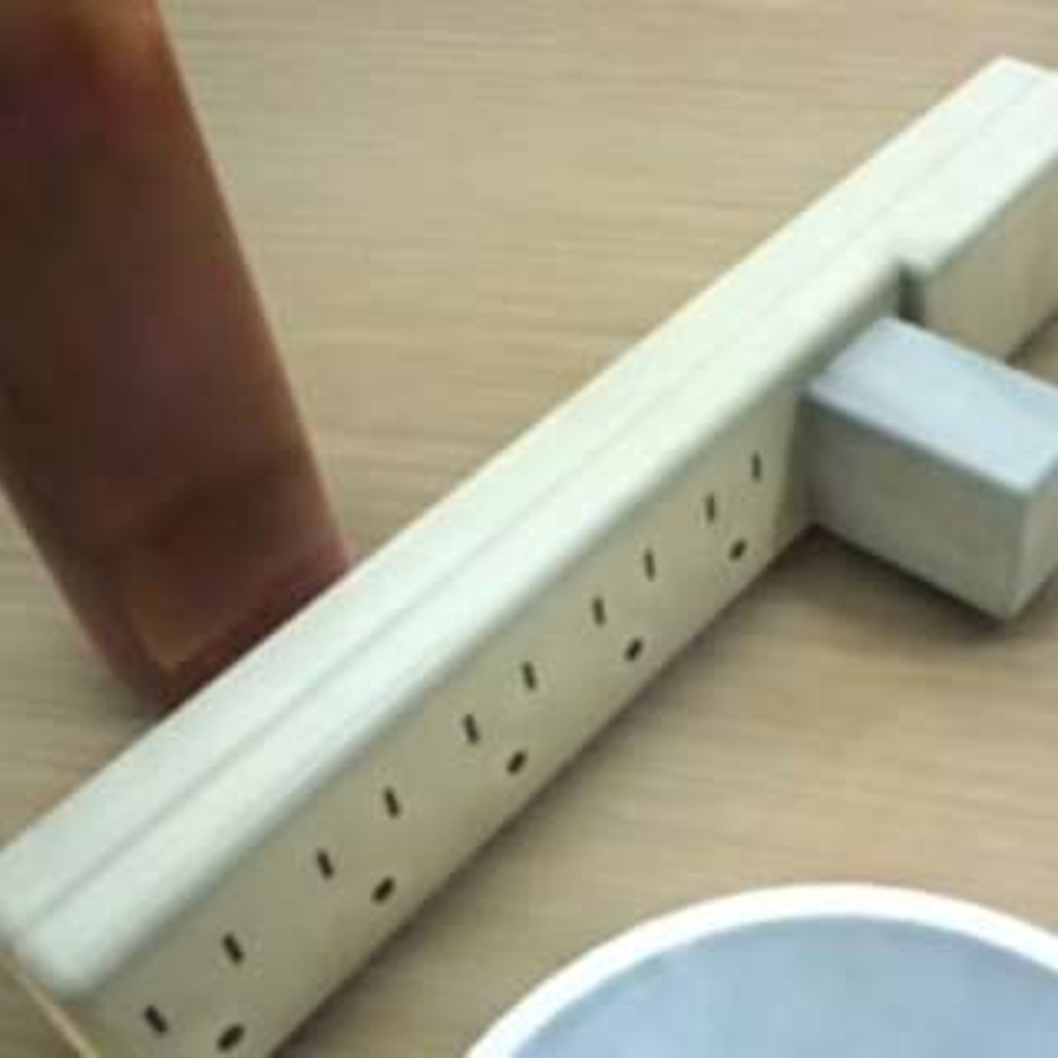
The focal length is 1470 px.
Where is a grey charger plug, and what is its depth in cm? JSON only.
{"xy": [996, 494], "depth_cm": 24.3}
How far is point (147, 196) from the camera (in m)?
0.199
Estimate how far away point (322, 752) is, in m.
0.200
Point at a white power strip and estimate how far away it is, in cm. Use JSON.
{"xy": [705, 447], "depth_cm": 24.4}
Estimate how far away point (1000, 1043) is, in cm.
14.1
